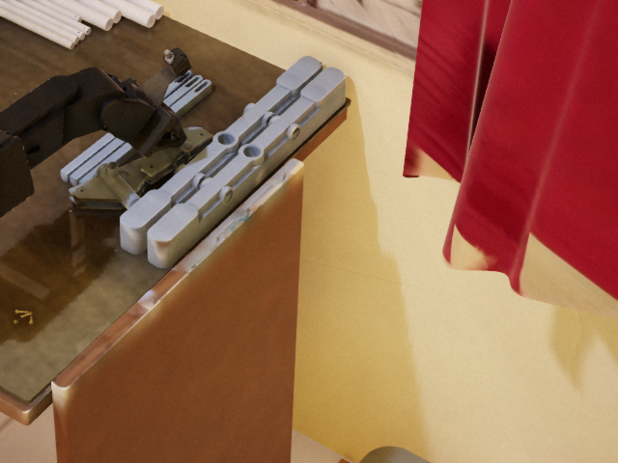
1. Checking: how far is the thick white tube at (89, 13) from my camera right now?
3.12m
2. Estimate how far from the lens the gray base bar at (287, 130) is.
2.92m
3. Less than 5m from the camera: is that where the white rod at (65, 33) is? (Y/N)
Y
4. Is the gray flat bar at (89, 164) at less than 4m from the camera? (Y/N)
Y
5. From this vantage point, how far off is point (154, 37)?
3.12m
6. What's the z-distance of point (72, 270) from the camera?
2.76m
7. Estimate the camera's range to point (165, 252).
2.75m
